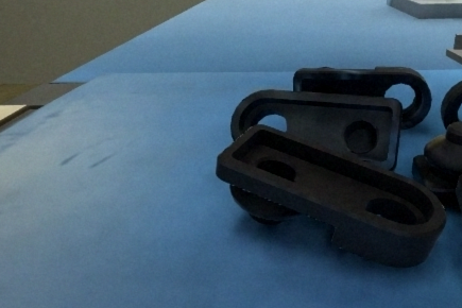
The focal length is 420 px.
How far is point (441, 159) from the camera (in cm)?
10.1
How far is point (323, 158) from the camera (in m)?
0.095
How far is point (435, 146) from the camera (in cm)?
10.5
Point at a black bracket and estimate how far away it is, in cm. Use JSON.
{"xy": [324, 174], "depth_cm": 9.4}
